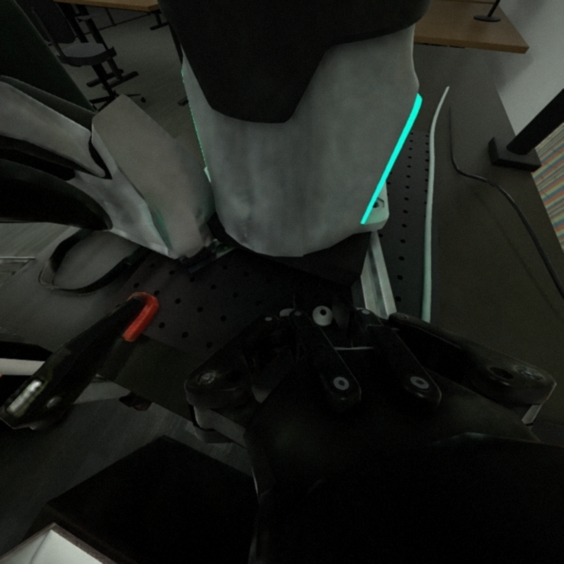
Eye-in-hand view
Distance from camera: which is greater, pixel (455, 256) or pixel (366, 166)? Use a full sentence.
Depth comparison of pixel (455, 256) and pixel (366, 166): the farther is pixel (455, 256).
Distance from camera: which is greater, pixel (360, 374) or pixel (172, 418)? Use a full sentence.
Depth comparison of pixel (360, 374) and pixel (172, 418): the farther is pixel (172, 418).
Distance from camera: which is greater, pixel (205, 452) or pixel (110, 393)? Use a full sentence.
Depth comparison of pixel (205, 452) and pixel (110, 393): the farther is pixel (205, 452).
Is pixel (236, 326) less than 10 centimetres away from where the picture was taken?
No.
Please give distance of pixel (360, 374) from pixel (455, 256). Use a full sentence.
A string stretched from pixel (360, 374) to pixel (455, 256) would measure 23.6 centimetres.
What is the true 3D distance from pixel (110, 393) to pixel (236, 326)? Use a full sentence.
The actual distance between pixel (110, 393) and pixel (236, 326) is close to 13.4 centimetres.
how far away is pixel (205, 452) from pixel (366, 166)
Use a full sentence.
The straight-line distance between pixel (366, 166) and pixel (205, 452) is 116.4 centimetres.
